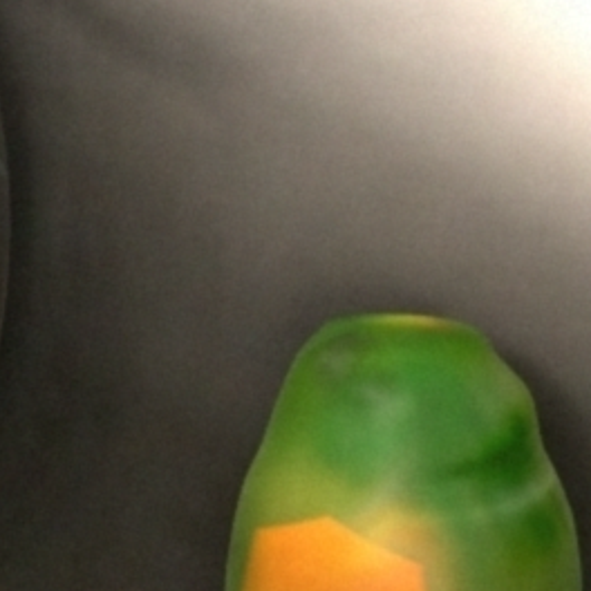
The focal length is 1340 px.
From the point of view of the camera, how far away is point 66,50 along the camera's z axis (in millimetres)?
188

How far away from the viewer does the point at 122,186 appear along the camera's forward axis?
0.620 feet

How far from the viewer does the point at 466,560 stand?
14.5 cm

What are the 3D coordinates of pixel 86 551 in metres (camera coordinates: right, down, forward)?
(-0.030, 0.036, 0.198)

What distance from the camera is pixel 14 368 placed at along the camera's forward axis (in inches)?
7.73

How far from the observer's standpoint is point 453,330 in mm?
154

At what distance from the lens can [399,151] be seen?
0.589 feet

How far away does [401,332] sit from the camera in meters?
0.151

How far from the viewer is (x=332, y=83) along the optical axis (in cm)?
18.0

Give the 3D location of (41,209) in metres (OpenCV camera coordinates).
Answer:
(-0.036, -0.012, 0.192)

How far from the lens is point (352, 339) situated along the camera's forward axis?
0.495ft

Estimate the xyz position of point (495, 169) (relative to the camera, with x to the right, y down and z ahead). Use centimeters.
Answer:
(2.7, -1.7, 17.7)
